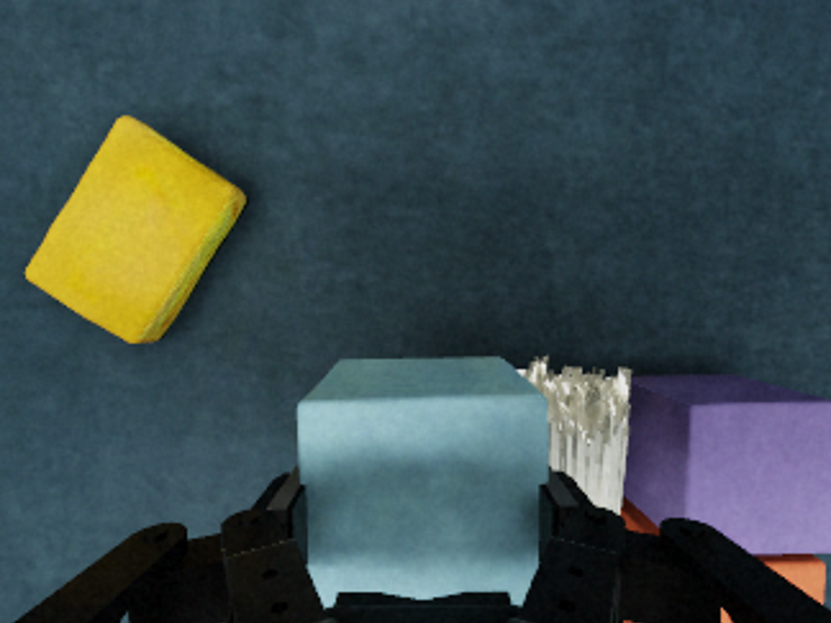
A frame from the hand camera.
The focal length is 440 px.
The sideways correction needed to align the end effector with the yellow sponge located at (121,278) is 6.1 inches left.
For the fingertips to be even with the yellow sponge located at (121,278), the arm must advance 3.4 inches.
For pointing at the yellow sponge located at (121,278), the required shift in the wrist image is up.
